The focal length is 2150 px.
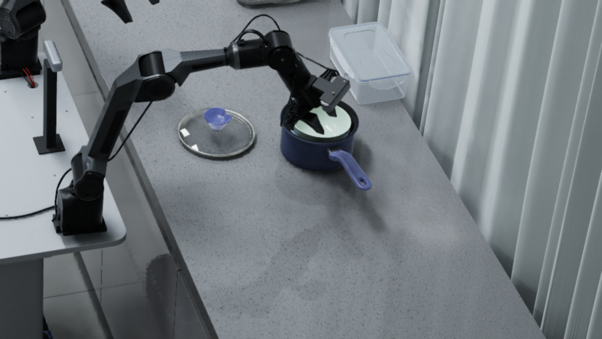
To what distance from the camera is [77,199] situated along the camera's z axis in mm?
4456

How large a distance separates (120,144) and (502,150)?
0.946 metres

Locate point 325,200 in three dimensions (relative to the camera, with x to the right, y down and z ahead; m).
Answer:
(0.053, 0.065, 4.533)

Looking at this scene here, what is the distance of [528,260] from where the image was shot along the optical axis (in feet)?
14.372

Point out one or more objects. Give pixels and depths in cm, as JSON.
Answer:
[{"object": "glass pot lid", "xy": [193, 129], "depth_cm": 465.0}, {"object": "dark blue saucepan", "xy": [293, 149], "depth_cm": 458.7}]

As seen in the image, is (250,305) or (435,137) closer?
(250,305)

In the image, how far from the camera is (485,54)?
437.7 centimetres

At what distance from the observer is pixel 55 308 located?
543.1 centimetres

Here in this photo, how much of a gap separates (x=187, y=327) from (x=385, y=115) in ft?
2.226

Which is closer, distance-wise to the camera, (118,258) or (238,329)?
(238,329)

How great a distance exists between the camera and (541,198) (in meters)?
4.278

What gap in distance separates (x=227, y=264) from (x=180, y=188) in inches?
9.92

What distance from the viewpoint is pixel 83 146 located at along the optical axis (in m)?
4.457

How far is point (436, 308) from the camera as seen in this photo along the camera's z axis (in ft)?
14.115

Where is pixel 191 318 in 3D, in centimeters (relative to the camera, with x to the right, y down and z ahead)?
(-22.6, 30.8, 445.5)

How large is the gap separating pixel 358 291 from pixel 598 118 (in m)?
0.667

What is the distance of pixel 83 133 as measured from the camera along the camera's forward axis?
4.803 meters

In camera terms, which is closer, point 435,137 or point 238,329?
point 238,329
